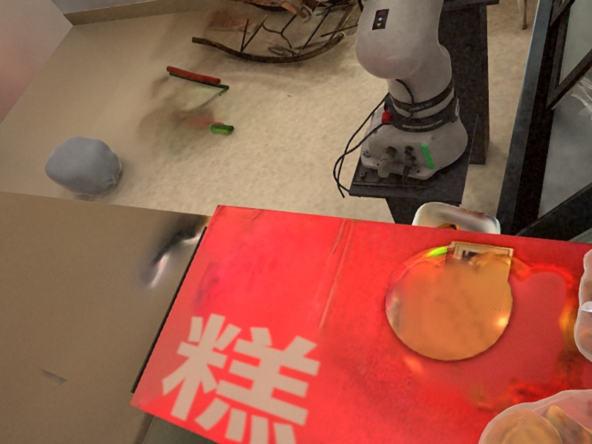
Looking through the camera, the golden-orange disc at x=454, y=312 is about 552 mm away.
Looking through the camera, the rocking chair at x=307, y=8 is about 2049 mm away.
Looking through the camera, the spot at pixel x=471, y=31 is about 1228 mm away.
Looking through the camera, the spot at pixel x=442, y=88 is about 724 mm away.
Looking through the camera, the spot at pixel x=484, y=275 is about 561 mm away.
